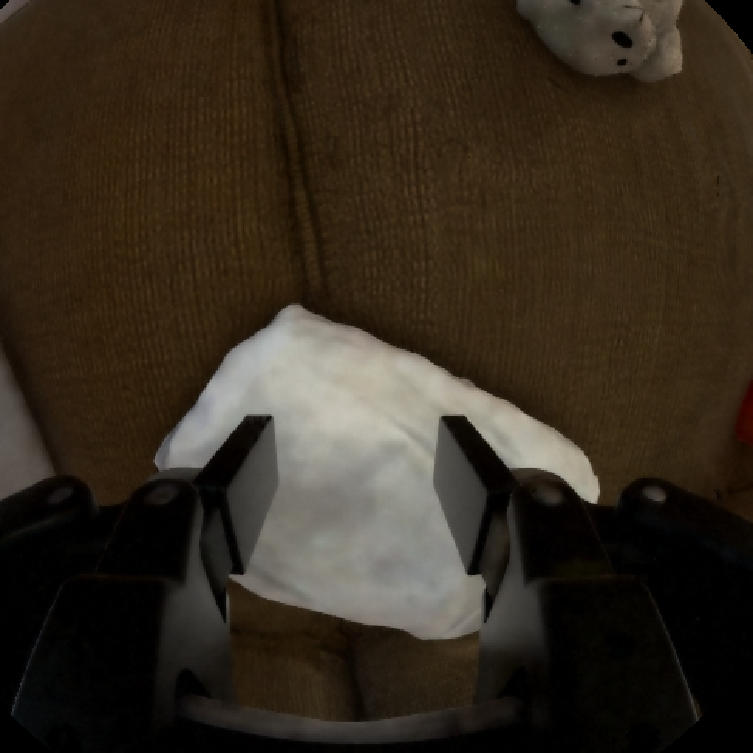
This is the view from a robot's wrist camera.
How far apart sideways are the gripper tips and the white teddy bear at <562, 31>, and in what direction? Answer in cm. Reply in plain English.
Centering the tool tip on the white teddy bear at <562, 31> calls for a sideways translation of 10 centimetres right.

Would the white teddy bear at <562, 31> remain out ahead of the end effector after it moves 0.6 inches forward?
yes

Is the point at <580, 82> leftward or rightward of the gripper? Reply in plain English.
Relative to the gripper, the point at <580, 82> is on the right.

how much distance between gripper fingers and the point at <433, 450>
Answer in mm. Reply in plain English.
Straight-line range from the fingertips to the point at <433, 450>: 45 millimetres.

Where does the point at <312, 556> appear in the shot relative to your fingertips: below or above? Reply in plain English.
In the shot, the point at <312, 556> is below the fingertips.

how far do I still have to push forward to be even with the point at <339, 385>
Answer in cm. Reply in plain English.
For the fingertips to be even with the point at <339, 385>, the arm must advance 3 centimetres.

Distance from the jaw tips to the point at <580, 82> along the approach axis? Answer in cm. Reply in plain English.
Ignoring sideways offset, the point at <580, 82> is ahead of the fingertips along the tool axis by 6 centimetres.

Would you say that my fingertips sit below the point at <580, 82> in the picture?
Yes.

